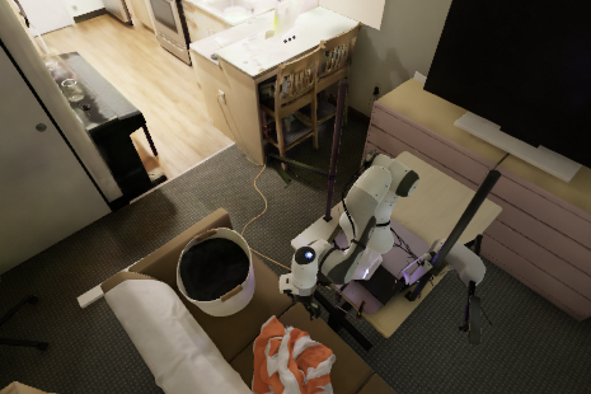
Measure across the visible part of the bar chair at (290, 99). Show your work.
Real size ≈ 44.5 cm
Edges: (267, 98), (316, 102)
Apparent size = √((316 − 267)² + (102 − 98)²) = 49 px
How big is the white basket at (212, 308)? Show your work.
Real size ≈ 47.0 cm
Edges: (209, 230), (220, 316)
Apparent size = √((220 − 209)² + (316 − 230)²) = 87 px
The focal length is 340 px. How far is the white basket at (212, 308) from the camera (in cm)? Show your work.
Depth = focal length × real size ÷ apparent size = 340 × 47.0 ÷ 87 = 183.7 cm
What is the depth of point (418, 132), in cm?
247.3
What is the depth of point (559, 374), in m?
2.12
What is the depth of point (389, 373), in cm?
214.8
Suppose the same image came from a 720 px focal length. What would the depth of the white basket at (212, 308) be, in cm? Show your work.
Depth = focal length × real size ÷ apparent size = 720 × 47.0 ÷ 87 = 389.0 cm
